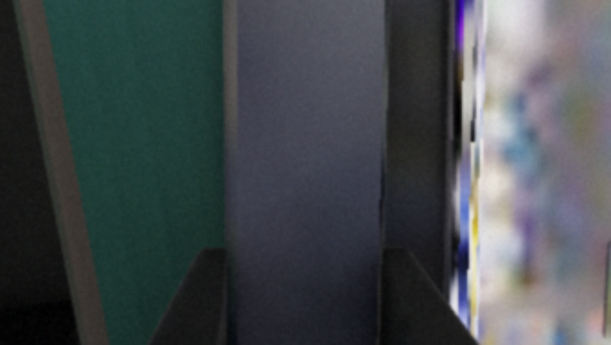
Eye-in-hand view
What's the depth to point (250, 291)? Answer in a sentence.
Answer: Point (250, 291) is at a depth of 4.4 inches.
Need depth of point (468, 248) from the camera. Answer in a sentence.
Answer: From where the picture was taken, point (468, 248) is about 4.4 inches away.
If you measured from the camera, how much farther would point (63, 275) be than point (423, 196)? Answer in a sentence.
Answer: From the viewpoint, point (63, 275) is farther than point (423, 196) by approximately 21.0 inches.
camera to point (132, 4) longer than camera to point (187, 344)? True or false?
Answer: true
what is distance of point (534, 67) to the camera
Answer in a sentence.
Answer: From where the picture was taken, point (534, 67) is about 4.5 inches away.
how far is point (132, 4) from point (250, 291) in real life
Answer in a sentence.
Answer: Point (132, 4) lies at a distance from point (250, 291) of about 2.2 inches.
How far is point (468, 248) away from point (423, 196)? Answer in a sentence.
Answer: Point (468, 248) and point (423, 196) are 0.4 inches apart.
